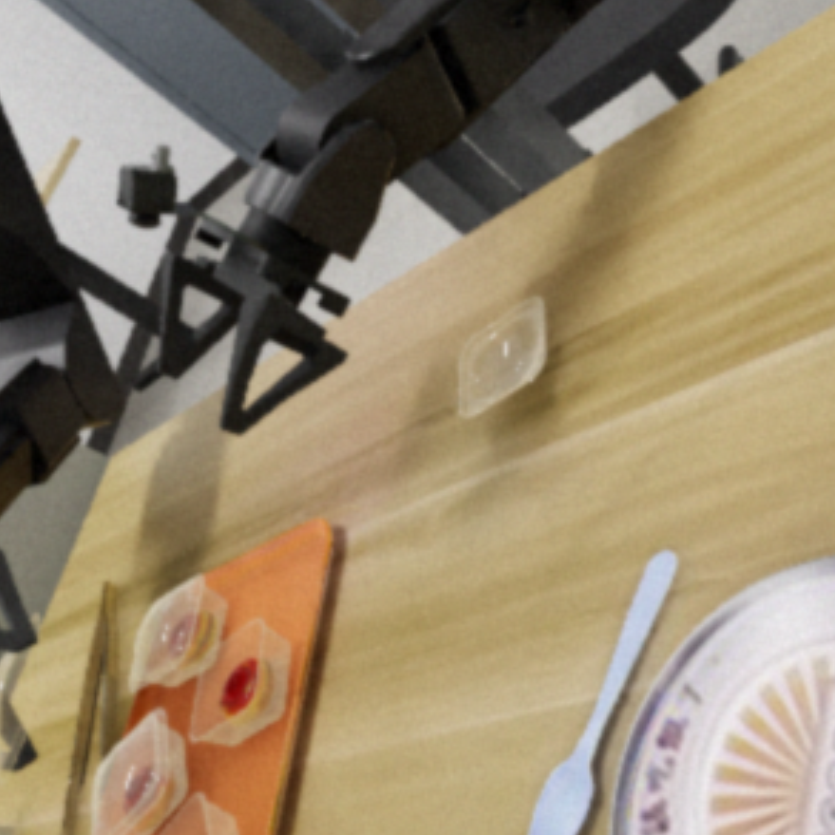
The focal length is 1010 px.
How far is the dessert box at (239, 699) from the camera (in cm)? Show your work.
Real size ≈ 8.1 cm
Endpoints: (232, 746), (253, 618)
Size in the image = √((253 - 232)² + (746 - 618)²) = 130 px
Distance = focal length × real size / size in the image = 1010 × 8.1 / 130 = 62.9 cm
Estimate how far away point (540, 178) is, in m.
1.036
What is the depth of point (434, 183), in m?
1.055
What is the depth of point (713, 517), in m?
0.497
